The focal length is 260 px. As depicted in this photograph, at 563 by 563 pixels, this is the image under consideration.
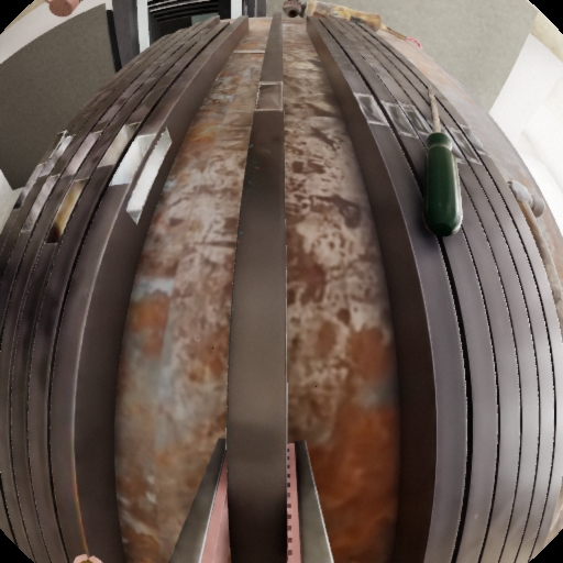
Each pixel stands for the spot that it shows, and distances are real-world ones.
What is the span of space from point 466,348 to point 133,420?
6.95 inches

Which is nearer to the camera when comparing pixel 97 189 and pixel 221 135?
pixel 97 189

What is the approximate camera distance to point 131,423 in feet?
0.371

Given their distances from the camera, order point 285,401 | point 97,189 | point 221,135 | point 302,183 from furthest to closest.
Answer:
1. point 221,135
2. point 302,183
3. point 97,189
4. point 285,401

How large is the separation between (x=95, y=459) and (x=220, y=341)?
0.324ft

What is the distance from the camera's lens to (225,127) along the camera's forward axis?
204mm

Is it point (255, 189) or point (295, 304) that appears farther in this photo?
point (295, 304)

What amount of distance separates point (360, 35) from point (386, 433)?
519 mm

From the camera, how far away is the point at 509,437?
0.251 feet

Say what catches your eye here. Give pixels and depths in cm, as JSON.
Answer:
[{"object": "long dark grey metal bar", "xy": [256, 267], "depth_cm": 8.9}]

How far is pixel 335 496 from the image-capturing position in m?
0.101

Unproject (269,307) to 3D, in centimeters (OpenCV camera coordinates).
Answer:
(-0.4, 0.8, 8.3)

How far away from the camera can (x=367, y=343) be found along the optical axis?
0.134 meters

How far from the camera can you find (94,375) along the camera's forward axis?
0.099 meters

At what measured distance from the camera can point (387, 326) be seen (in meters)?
0.138

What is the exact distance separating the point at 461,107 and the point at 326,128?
0.267m

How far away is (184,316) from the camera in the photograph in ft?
0.453

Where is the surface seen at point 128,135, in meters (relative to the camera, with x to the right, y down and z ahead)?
(-0.128, -0.121, 0.165)
